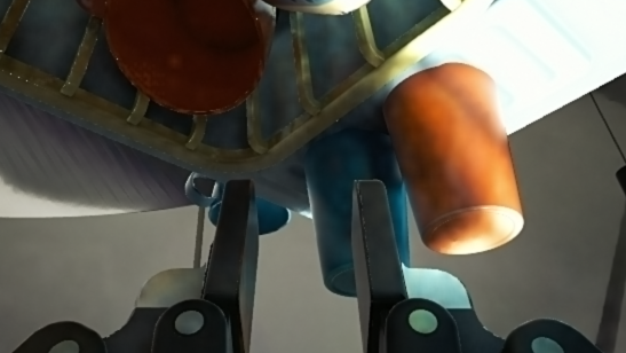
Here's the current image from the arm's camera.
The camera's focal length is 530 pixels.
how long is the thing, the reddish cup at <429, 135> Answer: Looks like 6.1 centimetres.
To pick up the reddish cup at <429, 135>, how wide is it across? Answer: 3.5 centimetres wide.
